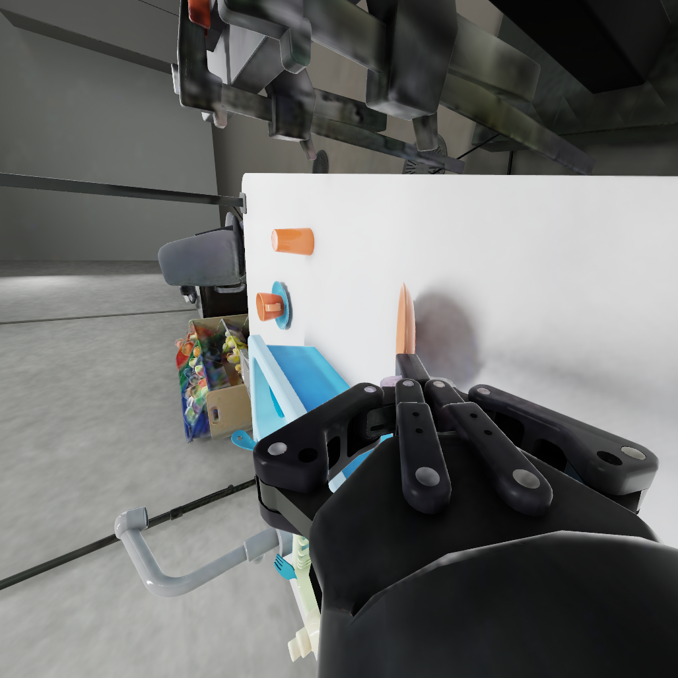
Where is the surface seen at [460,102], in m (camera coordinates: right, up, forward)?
(0.085, 0.162, 0.180)

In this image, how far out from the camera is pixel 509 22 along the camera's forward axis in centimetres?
51.7

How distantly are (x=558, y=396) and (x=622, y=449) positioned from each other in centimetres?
8.9

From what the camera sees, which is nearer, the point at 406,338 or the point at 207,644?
the point at 406,338

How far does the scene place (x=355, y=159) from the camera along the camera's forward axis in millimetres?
1328

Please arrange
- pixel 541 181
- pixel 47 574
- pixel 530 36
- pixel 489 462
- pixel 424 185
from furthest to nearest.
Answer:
pixel 47 574 → pixel 530 36 → pixel 424 185 → pixel 541 181 → pixel 489 462

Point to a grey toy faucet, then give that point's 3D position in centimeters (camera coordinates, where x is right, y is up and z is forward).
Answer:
(190,582), at (-17.1, -28.5, 33.7)

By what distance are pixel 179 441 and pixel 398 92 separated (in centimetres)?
169.7

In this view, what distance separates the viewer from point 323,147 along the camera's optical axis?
1.571 metres

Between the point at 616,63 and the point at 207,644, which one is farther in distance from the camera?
the point at 207,644

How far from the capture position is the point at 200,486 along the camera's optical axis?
1.260 meters

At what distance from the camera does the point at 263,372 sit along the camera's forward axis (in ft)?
1.226

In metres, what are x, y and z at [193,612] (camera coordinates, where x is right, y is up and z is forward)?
(-0.440, -0.845, 0.889)

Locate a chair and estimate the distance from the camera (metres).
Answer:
(240,250), 1.930 metres

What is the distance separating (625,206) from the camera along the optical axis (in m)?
0.119

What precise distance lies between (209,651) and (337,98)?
4.330 ft

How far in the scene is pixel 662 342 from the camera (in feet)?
0.377

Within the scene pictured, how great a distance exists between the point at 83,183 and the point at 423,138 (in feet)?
2.250

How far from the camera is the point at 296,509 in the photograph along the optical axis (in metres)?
0.077

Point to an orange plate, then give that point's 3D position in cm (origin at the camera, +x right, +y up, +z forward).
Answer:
(406, 331), at (4.3, 0.5, 16.5)
